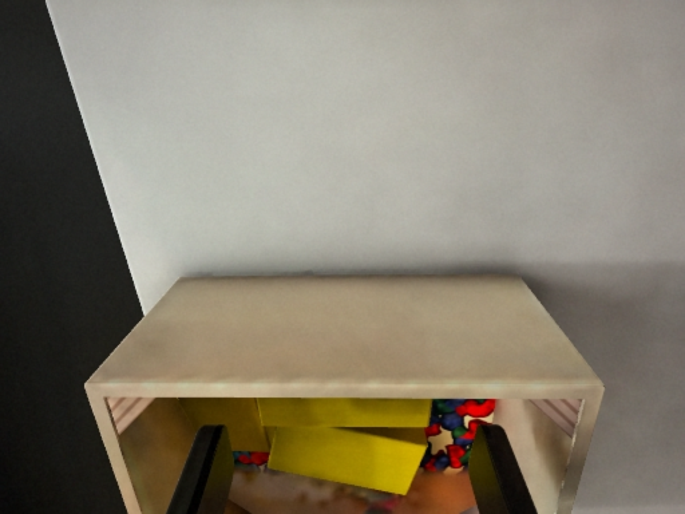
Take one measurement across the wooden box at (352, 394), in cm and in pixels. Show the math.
True size ≈ 13.1 cm
Edge pixels: (87, 394), (603, 394)
Size in pixels = 603 - 87 = 516 px
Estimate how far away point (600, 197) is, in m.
0.15
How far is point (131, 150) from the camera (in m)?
0.14
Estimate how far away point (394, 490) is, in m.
0.17
